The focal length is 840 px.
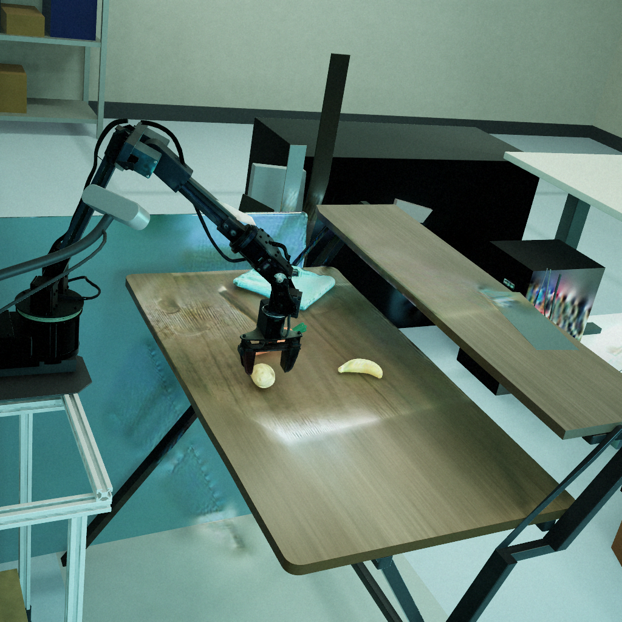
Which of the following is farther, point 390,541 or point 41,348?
point 41,348

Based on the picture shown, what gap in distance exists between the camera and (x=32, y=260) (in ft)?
3.022

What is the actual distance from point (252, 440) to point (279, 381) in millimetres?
174

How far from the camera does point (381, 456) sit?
3.964ft

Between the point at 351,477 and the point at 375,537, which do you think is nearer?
the point at 375,537

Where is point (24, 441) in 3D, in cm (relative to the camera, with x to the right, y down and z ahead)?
(-50.5, 23.0, 148.6)

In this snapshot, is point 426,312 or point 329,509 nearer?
point 329,509

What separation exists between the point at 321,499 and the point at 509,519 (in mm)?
255

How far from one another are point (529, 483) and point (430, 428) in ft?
0.554

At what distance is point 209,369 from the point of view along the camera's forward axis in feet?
4.423

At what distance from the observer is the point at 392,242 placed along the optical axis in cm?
159.1

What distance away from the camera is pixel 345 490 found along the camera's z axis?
3.693 feet

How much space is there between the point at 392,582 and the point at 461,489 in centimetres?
16.9

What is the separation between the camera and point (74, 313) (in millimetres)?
1241

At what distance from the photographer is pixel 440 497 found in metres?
1.145

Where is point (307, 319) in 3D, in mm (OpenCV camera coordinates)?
(-6, 15, 1561)

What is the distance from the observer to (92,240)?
0.955m
